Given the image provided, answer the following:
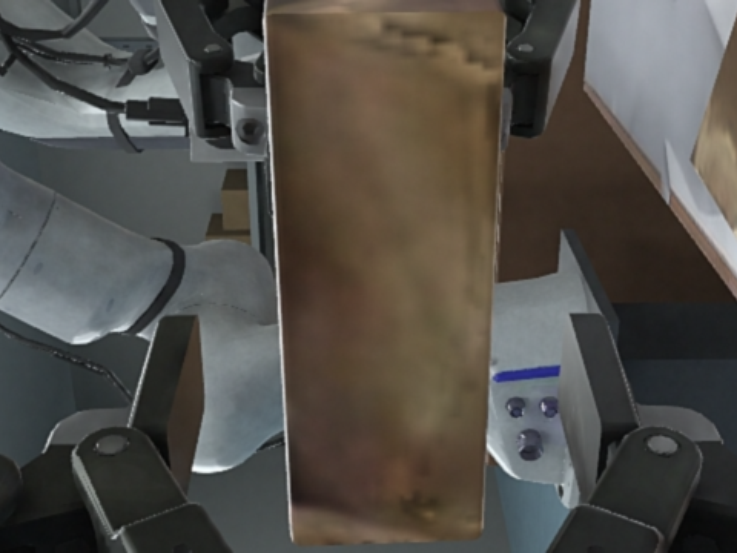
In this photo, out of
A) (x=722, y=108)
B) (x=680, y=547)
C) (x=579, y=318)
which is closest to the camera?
(x=680, y=547)

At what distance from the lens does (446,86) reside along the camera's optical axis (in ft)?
0.661

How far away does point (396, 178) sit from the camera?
0.209 meters

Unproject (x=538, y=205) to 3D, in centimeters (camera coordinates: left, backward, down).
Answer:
(-17.4, -109.2, -7.3)

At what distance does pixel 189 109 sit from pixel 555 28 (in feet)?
0.365

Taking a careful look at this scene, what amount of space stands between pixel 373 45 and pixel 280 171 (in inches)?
1.19

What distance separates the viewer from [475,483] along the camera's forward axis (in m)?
0.242

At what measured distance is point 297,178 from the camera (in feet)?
0.682

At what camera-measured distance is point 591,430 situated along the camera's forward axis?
17.2 cm

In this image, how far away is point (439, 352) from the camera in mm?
226

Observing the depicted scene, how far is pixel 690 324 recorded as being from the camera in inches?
39.26

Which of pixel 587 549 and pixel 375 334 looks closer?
pixel 587 549

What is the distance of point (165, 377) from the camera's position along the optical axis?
17.7 centimetres

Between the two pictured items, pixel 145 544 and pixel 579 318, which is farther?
pixel 579 318

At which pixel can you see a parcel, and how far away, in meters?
(343,111), 0.202 meters

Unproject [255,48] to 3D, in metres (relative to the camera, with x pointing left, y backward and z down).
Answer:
(0.053, -0.506, -0.108)

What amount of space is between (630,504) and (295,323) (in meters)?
0.094

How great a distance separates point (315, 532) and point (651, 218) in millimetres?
915
